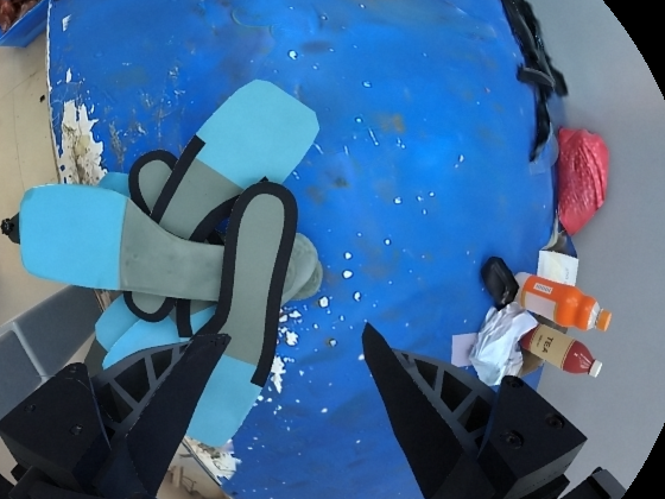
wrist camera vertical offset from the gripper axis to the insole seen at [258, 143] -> up: 106mm
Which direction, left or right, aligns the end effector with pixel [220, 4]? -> left
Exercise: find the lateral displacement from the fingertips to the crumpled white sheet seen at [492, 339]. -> right: 345mm
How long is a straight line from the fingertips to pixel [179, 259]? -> approx. 133mm
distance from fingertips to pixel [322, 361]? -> approx. 246mm
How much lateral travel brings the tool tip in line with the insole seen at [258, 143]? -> left: 28mm
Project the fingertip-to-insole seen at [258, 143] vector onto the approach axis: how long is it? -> approx. 103mm
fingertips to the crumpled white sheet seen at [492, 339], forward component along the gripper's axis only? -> approx. 240mm
